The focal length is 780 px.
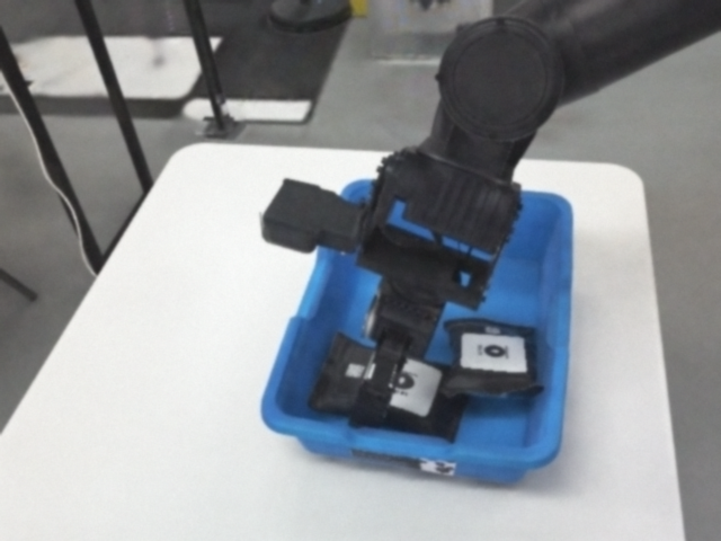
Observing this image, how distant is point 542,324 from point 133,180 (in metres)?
1.788

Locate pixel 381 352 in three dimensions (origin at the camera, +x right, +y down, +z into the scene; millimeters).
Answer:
(16, 61, 586)

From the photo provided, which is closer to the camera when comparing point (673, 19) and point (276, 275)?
point (673, 19)

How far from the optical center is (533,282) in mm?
805

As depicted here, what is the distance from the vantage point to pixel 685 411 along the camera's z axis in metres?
1.568

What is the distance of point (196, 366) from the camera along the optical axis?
76.8 cm

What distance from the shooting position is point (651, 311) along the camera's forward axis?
2.515 ft

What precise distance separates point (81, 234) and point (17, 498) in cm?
128.0

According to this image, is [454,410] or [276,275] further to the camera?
[276,275]

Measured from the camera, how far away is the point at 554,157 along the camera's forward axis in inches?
86.33

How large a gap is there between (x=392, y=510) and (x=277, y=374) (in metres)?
0.146

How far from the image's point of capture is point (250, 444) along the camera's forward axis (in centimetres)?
69.8

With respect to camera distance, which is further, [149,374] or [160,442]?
[149,374]

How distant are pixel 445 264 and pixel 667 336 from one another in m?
1.293

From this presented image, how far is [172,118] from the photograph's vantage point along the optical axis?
250.7 cm

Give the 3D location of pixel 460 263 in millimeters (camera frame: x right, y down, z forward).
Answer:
(75, -6, 587)

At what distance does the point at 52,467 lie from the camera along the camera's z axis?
0.700 meters
